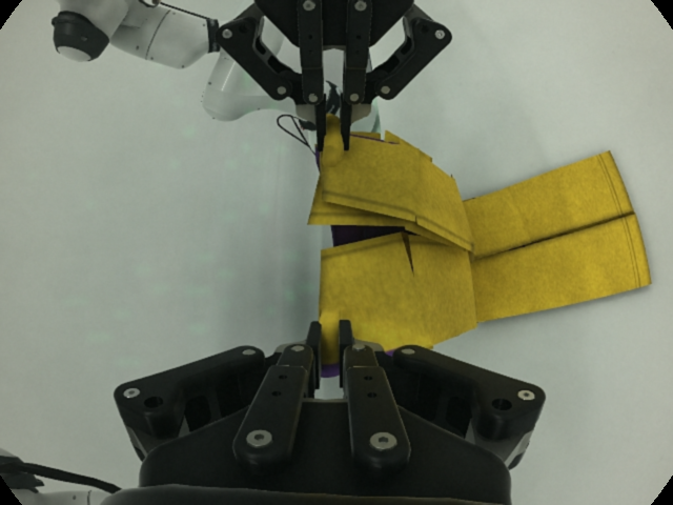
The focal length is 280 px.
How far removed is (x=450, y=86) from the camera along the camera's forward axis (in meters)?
0.355

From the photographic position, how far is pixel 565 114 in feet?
0.736

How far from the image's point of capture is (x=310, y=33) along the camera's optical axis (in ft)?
0.361

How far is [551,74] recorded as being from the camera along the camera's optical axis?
0.232 meters

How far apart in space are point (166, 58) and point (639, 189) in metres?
0.714

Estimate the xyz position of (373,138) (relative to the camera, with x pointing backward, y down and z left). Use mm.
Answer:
(-201, -88, -29)

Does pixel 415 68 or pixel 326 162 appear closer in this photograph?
pixel 415 68

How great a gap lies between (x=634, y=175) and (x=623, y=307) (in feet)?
0.456

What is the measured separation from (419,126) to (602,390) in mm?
434

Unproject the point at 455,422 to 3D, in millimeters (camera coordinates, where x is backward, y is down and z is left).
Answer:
(-77, 58, -41)

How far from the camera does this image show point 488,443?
0.176 feet

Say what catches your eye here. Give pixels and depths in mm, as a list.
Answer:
- shirt (405, 235): 189 mm

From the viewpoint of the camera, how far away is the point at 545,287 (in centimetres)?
23.1

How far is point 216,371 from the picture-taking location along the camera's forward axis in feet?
0.268

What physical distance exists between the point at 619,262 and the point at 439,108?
12.90 inches

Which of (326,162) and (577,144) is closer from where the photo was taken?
(326,162)

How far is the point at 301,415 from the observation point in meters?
0.065

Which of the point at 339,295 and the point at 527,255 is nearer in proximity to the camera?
the point at 339,295
